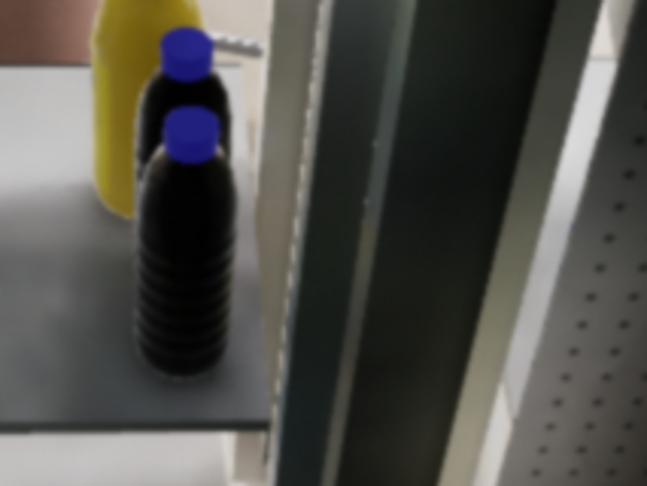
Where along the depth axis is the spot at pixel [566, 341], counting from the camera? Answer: about 105.7 cm
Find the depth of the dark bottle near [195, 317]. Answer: about 106.4 cm
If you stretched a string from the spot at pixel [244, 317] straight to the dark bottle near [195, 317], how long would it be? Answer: about 9.5 cm
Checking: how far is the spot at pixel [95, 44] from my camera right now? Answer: about 111.4 cm
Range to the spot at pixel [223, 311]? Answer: about 108.1 cm
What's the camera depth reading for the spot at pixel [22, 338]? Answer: about 112.5 cm
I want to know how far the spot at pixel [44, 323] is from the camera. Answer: about 113.6 cm
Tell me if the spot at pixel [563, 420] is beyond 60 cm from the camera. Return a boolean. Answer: true
